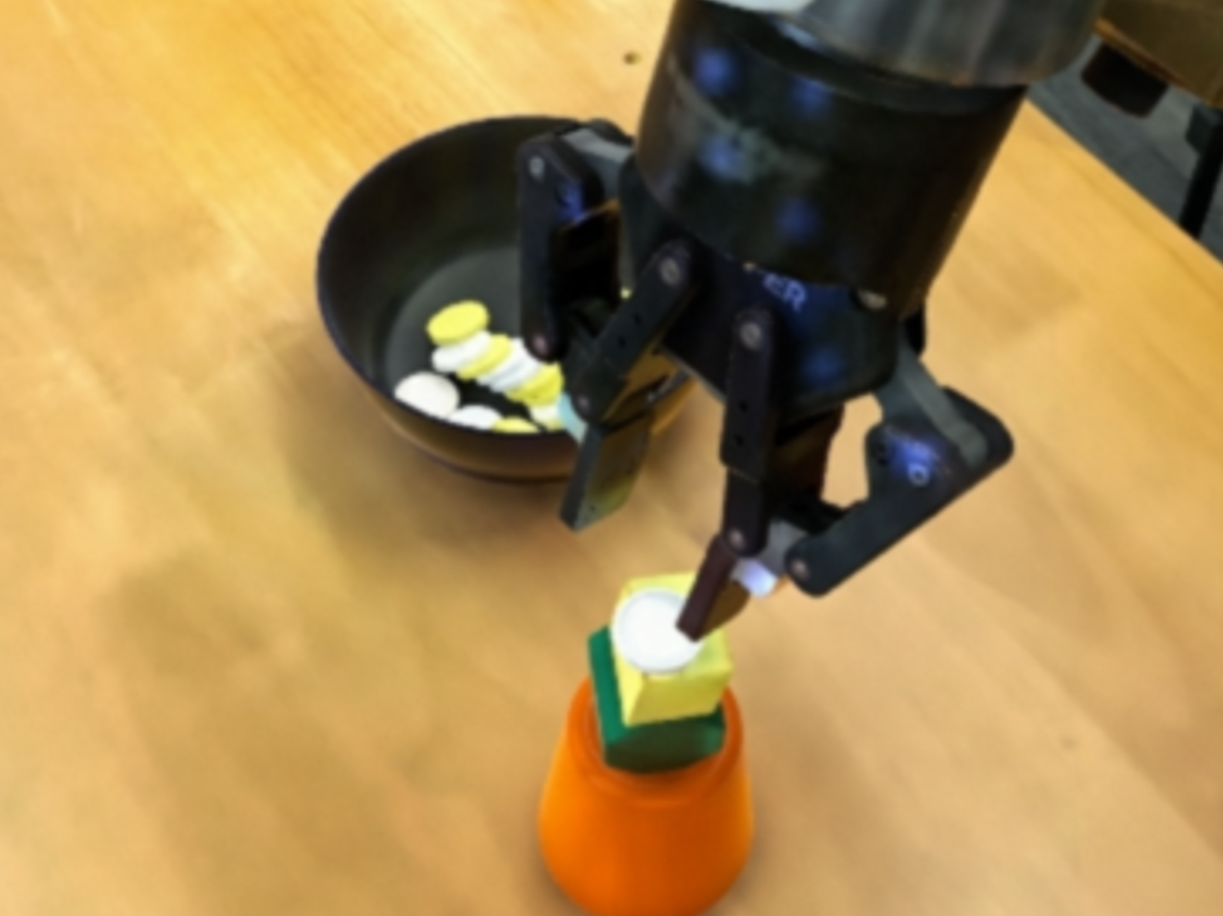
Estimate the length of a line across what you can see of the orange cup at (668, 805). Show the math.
Real span ≈ 7.1 cm
Endpoints: (544, 794), (752, 814)
Apparent span = √((752 - 544)² + (814 - 794)²) = 209 px
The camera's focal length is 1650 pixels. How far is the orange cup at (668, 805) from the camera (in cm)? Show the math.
Distance = focal length × real span / apparent span = 1650 × 7.1 / 209 = 56.1 cm
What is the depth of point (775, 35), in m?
0.315
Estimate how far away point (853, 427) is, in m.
0.709
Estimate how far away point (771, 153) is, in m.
0.317
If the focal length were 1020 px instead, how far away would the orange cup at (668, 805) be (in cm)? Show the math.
Distance = focal length × real span / apparent span = 1020 × 7.1 / 209 = 34.7 cm
